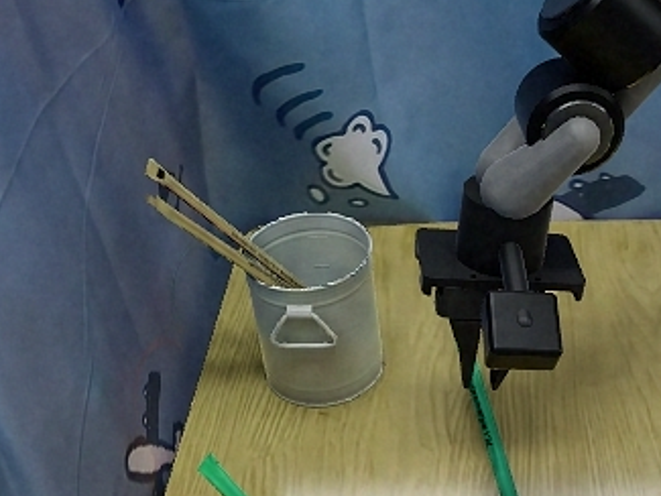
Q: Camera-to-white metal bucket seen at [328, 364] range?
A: 84.6 cm
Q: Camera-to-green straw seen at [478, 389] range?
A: 85.9 cm
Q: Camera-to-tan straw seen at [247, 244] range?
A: 84.4 cm
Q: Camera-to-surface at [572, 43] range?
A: 62.5 cm
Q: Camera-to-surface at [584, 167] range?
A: 66.3 cm
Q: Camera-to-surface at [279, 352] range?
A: 85.0 cm
